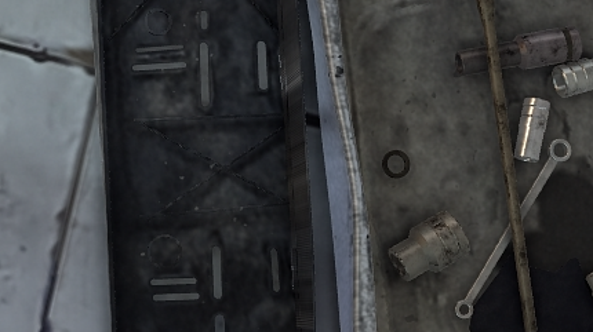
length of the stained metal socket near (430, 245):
4.9 cm
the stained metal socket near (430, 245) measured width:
3.1 cm
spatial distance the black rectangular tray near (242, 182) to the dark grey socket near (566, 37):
22.6 cm
